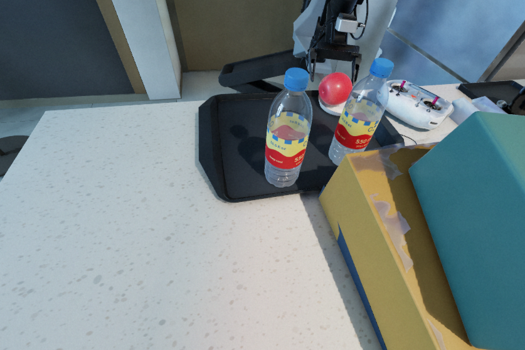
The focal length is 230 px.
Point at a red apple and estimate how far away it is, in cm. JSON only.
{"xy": [333, 93], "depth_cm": 56.2}
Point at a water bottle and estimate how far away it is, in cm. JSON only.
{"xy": [367, 91], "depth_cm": 35.4}
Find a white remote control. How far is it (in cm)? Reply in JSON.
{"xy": [422, 115], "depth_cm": 54.8}
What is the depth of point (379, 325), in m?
0.284
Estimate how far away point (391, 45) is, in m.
1.263
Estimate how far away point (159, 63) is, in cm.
169.5
